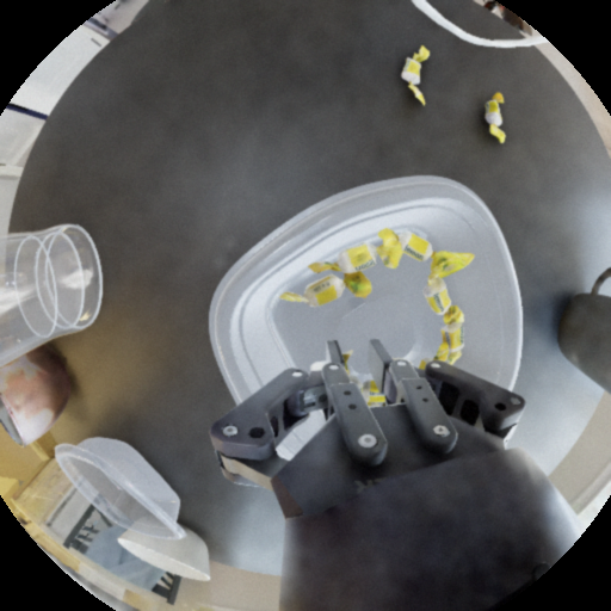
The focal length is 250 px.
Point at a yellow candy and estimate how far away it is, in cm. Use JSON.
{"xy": [359, 282], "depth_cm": 14.5}
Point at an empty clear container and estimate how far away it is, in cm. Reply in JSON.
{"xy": [121, 488], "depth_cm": 23.0}
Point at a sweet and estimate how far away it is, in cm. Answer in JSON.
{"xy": [413, 66], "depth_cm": 10.9}
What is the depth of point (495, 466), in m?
0.030
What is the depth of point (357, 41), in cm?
10.9
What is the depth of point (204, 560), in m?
0.210
